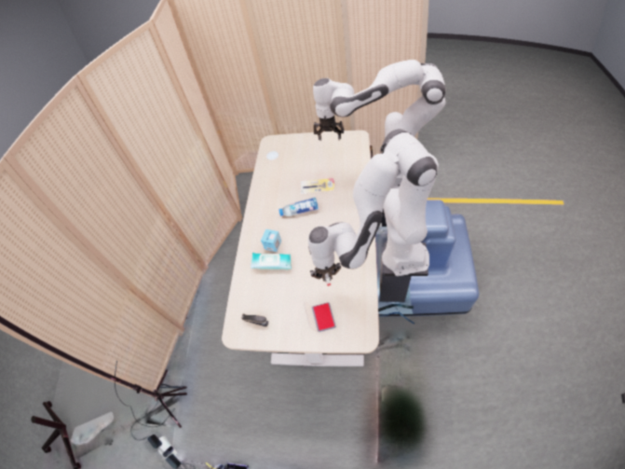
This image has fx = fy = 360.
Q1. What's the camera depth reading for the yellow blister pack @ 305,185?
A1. Depth: 6.5 feet.

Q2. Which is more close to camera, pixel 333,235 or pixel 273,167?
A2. Pixel 333,235, I think.

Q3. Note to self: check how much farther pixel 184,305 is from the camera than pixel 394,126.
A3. 2.5 feet, approximately.

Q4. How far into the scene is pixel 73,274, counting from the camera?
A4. Looks like 4.5 feet.

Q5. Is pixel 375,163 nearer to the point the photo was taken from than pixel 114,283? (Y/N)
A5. Y.

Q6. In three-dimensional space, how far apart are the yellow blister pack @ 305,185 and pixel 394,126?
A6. Best guess: 2.0 feet.

